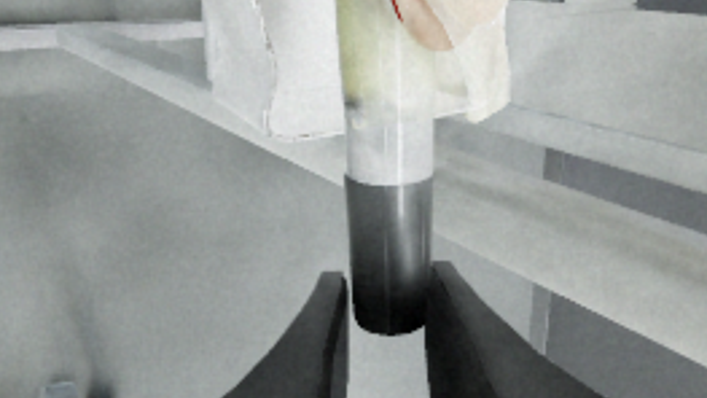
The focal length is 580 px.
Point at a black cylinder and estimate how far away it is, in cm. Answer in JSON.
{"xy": [399, 291], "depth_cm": 10.3}
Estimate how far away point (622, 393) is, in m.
1.39
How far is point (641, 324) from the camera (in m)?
0.15
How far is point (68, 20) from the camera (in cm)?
64.2
